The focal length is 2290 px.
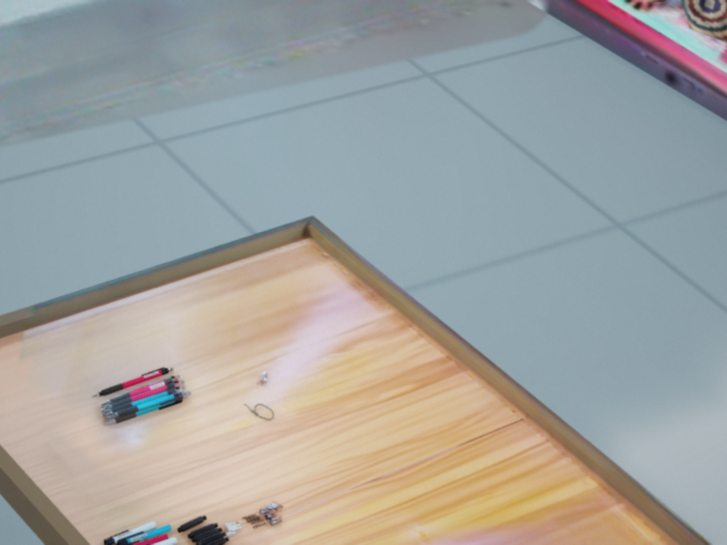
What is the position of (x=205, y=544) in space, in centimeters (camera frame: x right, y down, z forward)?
(-22.6, 39.0, 326.8)

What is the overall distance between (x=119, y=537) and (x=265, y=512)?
22.2 cm

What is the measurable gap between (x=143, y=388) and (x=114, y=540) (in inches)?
14.02

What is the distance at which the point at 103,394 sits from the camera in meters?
3.546

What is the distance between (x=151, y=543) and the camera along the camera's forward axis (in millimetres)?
3265

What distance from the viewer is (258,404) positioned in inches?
140.06

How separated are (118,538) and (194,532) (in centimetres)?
10.9

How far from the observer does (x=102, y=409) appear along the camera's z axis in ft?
11.488

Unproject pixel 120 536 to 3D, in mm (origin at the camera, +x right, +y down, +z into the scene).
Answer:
(-348, 378, 3267)

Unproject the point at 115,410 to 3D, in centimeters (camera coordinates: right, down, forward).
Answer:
(-38.1, 21.1, 349.9)

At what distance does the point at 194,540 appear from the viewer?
3.277 m

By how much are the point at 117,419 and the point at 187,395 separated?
130mm

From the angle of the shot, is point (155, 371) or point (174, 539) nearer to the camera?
point (174, 539)

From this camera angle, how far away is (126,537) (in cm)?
326.6

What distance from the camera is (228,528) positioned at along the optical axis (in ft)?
10.849

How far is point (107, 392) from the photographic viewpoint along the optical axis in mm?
3548

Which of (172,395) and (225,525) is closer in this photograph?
(225,525)

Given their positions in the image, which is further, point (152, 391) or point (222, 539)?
point (152, 391)

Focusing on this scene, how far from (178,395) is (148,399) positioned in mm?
48

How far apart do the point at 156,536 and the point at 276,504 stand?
7.61 inches

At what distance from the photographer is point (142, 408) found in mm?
3512
